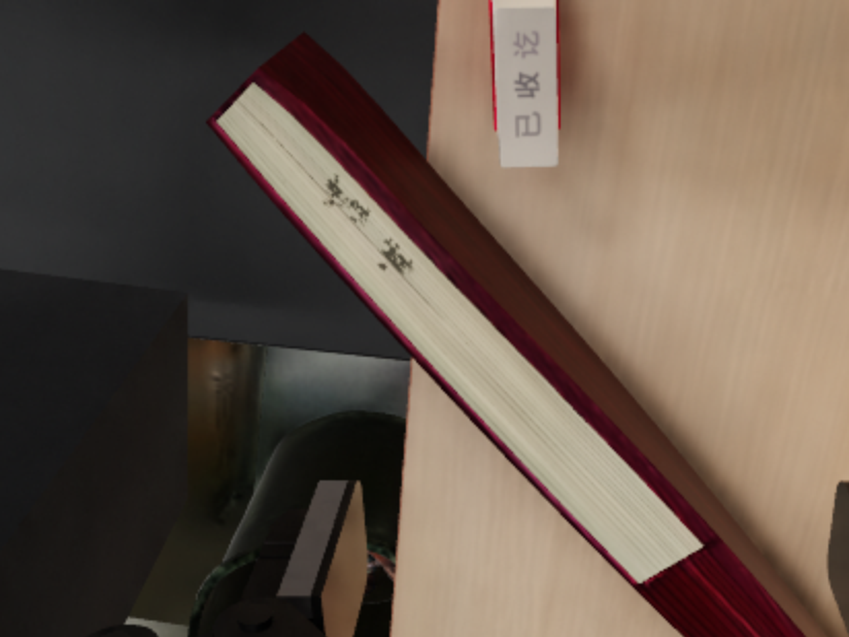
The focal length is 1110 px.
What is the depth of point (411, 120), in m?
0.82
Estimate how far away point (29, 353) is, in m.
0.55
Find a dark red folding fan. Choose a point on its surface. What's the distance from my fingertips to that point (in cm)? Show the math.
Where the fingertips would meet: pixel (596, 506), depth ≈ 20.8 cm
Dark red folding fan: pixel (398, 219), depth ≈ 29.1 cm
Ahead = object depth - fingertip depth = 29.1 - 20.8 = 8.3 cm
Right of the fingertips ≈ -4.9 cm
Down from the fingertips ≈ -6.8 cm
Total distance = √(ahead² + right² + down²) = √(8.3² + (-4.9)² + (-6.8)²) = 11.8 cm
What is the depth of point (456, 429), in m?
0.35
